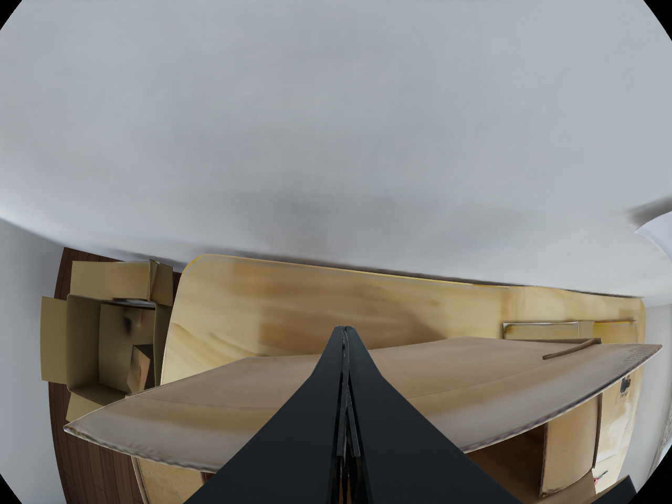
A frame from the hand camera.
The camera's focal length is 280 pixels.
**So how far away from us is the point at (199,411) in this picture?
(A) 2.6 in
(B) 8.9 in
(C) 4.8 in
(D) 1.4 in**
C

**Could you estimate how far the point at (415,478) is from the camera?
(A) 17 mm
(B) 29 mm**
B

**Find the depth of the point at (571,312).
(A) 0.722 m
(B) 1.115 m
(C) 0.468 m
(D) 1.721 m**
C

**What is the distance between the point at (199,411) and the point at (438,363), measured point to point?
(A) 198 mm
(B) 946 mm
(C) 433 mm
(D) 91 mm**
A

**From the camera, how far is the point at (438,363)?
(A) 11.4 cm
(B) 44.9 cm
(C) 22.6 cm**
C

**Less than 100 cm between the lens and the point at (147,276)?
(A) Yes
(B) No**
A

